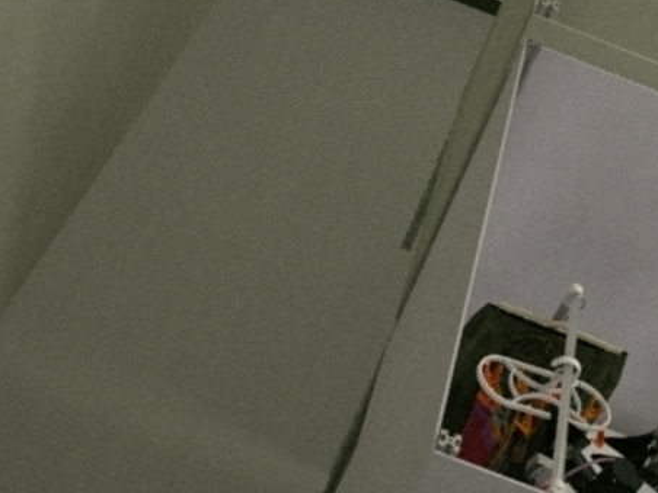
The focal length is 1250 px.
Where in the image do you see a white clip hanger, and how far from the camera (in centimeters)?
[549,394], 250.3 centimeters

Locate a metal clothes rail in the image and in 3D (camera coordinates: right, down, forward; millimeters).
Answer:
[561, 450], at (421, 369, 2260)

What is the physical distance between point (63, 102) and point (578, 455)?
6.493 feet

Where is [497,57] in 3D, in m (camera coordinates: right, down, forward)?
(0.454, -0.511, 3.363)

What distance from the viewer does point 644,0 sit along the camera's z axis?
4008mm

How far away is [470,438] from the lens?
8.714 feet

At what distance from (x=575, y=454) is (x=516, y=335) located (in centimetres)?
39.9

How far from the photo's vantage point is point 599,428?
2.500 m

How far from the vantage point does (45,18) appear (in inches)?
125.60

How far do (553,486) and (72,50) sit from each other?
2019 millimetres

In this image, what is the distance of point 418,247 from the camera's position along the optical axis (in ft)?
11.717

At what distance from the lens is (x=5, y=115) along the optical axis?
317.0 centimetres

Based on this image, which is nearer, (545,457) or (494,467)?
(545,457)

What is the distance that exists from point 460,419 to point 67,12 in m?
1.506

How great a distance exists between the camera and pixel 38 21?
10.298 ft

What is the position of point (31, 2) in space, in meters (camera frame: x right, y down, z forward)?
(-0.708, -0.583, 3.022)

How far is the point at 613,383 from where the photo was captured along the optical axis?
107.65 inches
